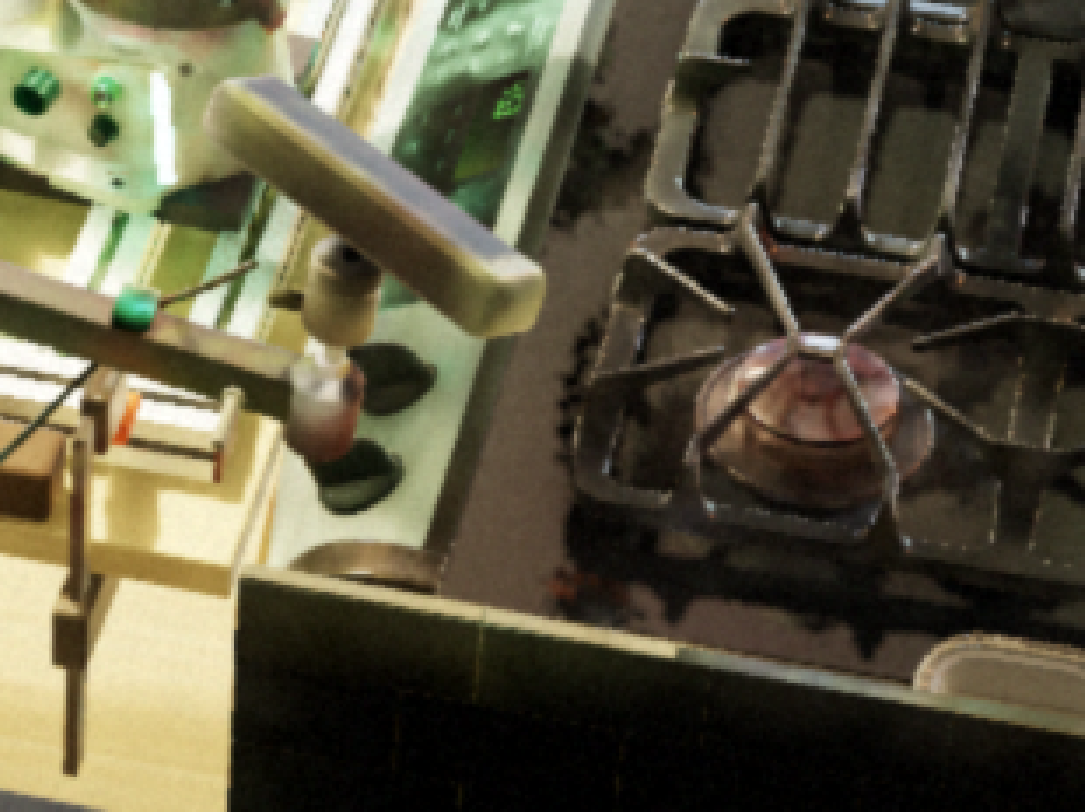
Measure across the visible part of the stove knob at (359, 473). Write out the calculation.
Actual span ≈ 4.8 cm
Edge pixels: (318, 492), (401, 456)
Span in the image = √((401 - 318)² + (492 - 456)²) = 90 px
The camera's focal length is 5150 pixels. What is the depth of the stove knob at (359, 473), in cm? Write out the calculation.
Depth = focal length · actual span / span in the image = 5150 · 4.8 / 90 = 274.7 cm
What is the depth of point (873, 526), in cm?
257.6
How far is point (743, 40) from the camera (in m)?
2.939
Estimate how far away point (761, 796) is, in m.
2.182
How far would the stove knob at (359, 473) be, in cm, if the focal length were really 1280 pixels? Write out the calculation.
Depth = focal length · actual span / span in the image = 1280 · 4.8 / 90 = 68.3 cm
